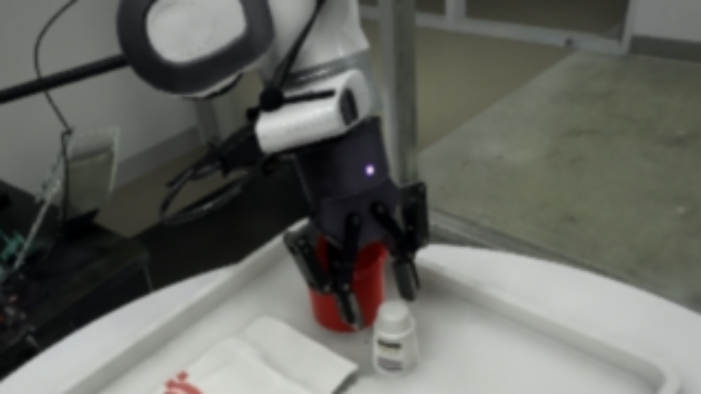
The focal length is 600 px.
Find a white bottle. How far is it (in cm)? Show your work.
Pixel: (392, 331)
Edges: (396, 299), (396, 378)
Span in pixels = 378 - 299 = 79 px
Actual span ~ 7.9 cm
Distance from the camera = focal length * actual span / span in pixels = 600 * 7.9 / 79 = 60.0 cm
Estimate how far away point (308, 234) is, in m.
0.50
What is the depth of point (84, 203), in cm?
86.3
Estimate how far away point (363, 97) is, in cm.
44.9
